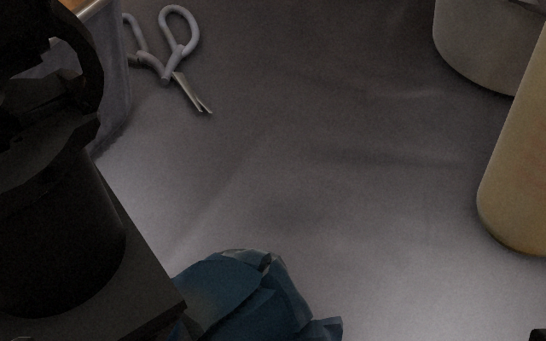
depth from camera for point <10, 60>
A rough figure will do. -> 17 centimeters or so.
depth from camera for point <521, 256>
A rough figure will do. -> 47 centimeters or so.
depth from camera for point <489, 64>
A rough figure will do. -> 58 centimeters or so.
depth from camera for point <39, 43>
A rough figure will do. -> 16 centimeters or so.
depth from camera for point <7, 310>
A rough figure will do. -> 22 centimeters or so.
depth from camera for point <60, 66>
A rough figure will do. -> 43 centimeters or so.
